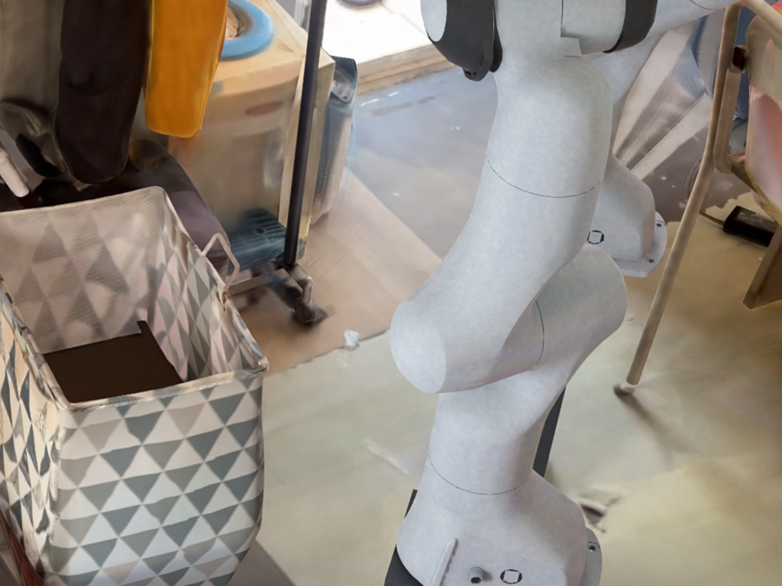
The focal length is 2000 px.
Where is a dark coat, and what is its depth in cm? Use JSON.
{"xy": [79, 48], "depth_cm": 251.1}
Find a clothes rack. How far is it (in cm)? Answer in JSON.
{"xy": [285, 262], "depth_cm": 312.6}
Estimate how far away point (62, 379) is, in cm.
249.1
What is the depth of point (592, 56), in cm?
237.1
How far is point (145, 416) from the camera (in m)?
2.216
